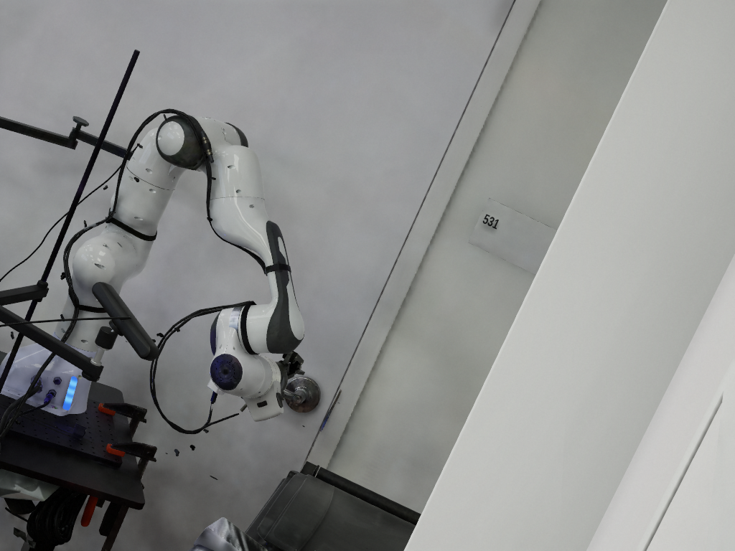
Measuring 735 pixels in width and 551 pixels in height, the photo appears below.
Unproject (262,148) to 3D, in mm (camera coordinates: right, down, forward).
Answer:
(-247, -299, 4624)

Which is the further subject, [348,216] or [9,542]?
[9,542]

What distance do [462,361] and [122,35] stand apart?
3.644ft

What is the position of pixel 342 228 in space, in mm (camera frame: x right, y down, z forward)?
(-60, -110, 4619)

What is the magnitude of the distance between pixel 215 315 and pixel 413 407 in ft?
1.713

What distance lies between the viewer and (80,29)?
466.3 centimetres

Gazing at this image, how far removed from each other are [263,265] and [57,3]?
3.645ft

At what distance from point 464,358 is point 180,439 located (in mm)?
730

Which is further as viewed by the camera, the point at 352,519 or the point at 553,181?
the point at 553,181

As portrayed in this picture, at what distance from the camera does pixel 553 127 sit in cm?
449.0

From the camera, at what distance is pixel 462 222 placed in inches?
179.91

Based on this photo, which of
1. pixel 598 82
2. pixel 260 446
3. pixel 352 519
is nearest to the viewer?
pixel 352 519

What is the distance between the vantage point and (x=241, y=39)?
459.0 centimetres

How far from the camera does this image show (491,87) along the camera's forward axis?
449.2cm

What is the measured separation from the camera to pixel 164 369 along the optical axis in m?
4.766

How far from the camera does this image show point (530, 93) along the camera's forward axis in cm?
448.8

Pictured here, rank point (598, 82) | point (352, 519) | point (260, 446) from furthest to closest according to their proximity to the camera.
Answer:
point (260, 446) → point (598, 82) → point (352, 519)

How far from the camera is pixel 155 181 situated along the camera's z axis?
13.167 feet

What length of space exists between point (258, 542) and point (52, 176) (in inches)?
52.66

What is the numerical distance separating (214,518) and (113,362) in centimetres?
45.4

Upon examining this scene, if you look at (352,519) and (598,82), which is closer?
(352,519)

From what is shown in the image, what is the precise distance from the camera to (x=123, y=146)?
4.691 meters

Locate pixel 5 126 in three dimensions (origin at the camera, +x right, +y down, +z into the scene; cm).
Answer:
(-80.0, -32.9, 434.9)
